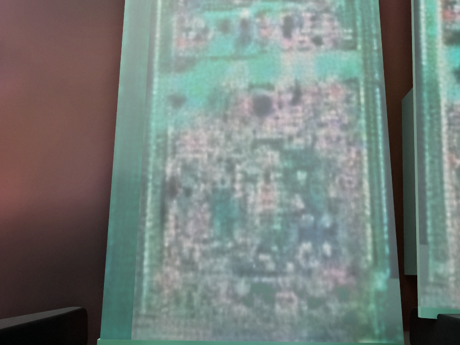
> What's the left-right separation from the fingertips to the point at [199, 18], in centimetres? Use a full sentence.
In the left-right direction, the point at [199, 18] is displaced from the claw by 1.4 centimetres left.
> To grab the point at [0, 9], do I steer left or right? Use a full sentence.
For alignment with the point at [0, 9], the direction of travel is left.
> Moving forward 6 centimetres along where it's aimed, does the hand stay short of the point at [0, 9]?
no
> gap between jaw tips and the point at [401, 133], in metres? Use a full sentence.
The distance from the fingertips to the point at [401, 133] is 0.075 metres.
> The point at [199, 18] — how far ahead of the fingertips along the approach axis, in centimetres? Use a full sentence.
Ignoring sideways offset, the point at [199, 18] is ahead of the fingertips along the approach axis by 0.6 centimetres.
